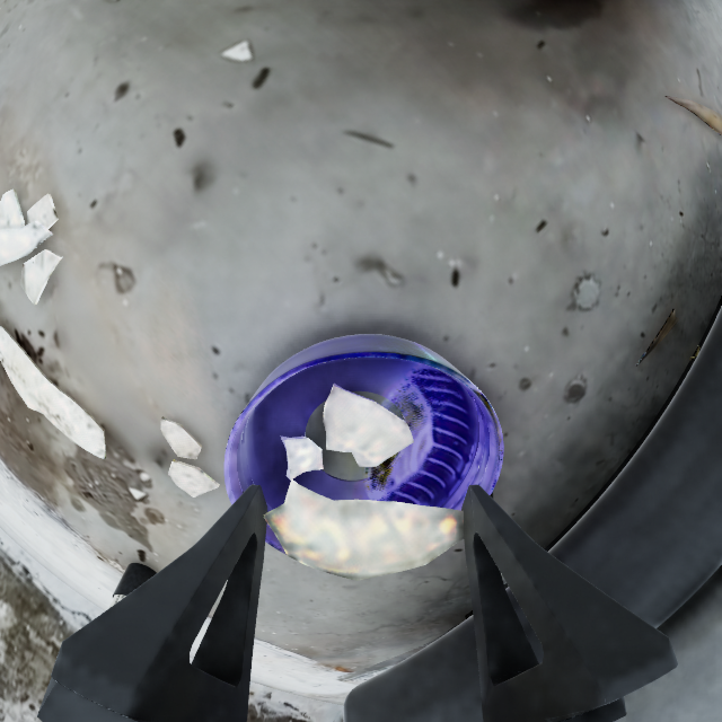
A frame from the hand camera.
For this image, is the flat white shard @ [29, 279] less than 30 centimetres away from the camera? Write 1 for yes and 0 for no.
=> 1
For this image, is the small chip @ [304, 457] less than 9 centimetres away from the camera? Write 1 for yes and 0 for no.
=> 0
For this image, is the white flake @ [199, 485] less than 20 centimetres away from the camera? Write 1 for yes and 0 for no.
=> 1
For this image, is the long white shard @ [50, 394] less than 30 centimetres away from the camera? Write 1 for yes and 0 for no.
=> 1
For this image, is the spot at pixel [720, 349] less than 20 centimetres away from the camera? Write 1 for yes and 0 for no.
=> 1
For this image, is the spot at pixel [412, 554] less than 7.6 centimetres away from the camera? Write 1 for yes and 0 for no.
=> 0
